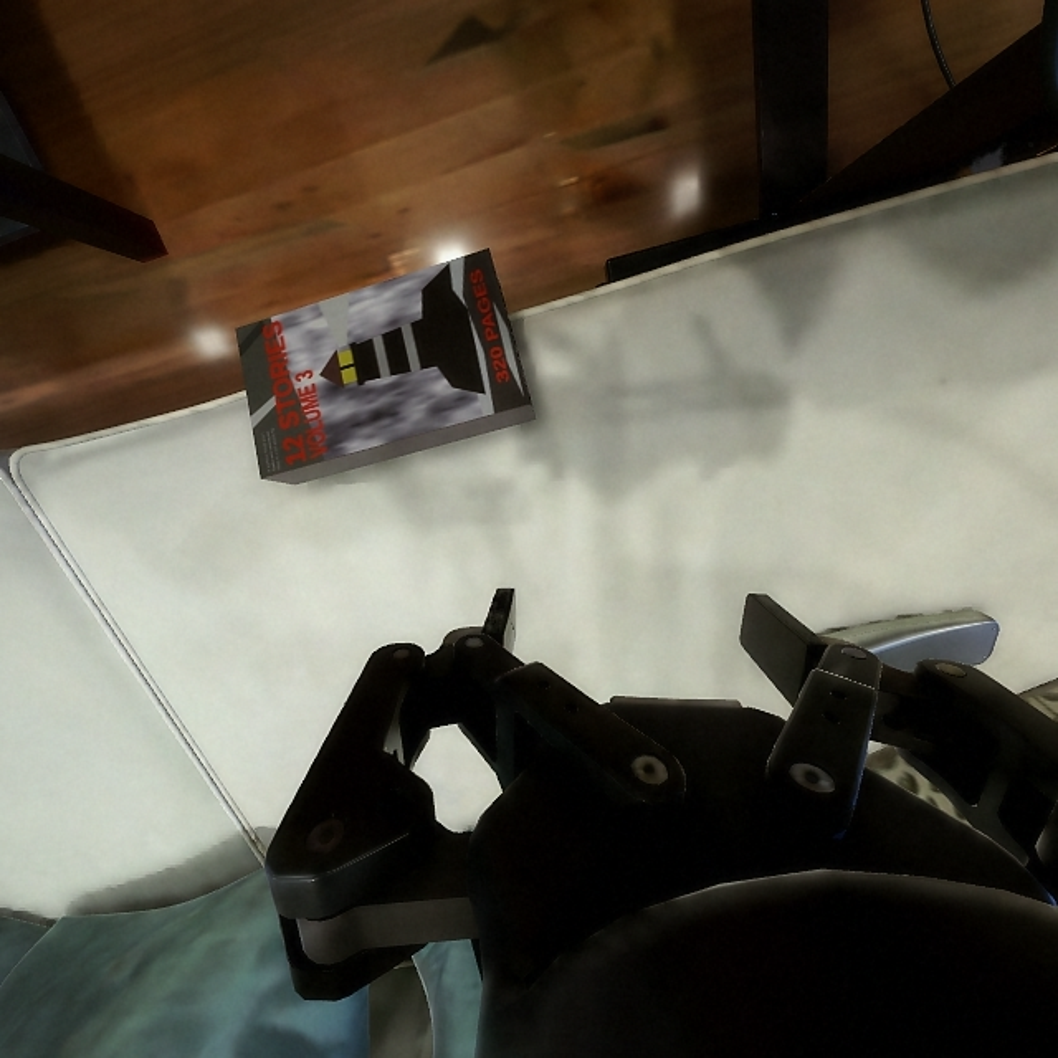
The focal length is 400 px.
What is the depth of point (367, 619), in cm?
31.1
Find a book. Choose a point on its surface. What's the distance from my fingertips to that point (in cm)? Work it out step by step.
Where the fingertips would meet: pixel (622, 600), depth ≈ 16.7 cm
Book: pixel (329, 394), depth ≈ 24.3 cm
Ahead = object depth − fingertip depth = 24.3 − 16.7 = 7.6 cm
Right of the fingertips ≈ -16.0 cm
Down from the fingertips ≈ -11.1 cm
Straight-line distance = √(ahead² + right² + down²) = √(7.6² + (-16.0)² + (-11.1)²) = 20.9 cm
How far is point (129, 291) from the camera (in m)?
0.696
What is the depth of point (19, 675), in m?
0.357
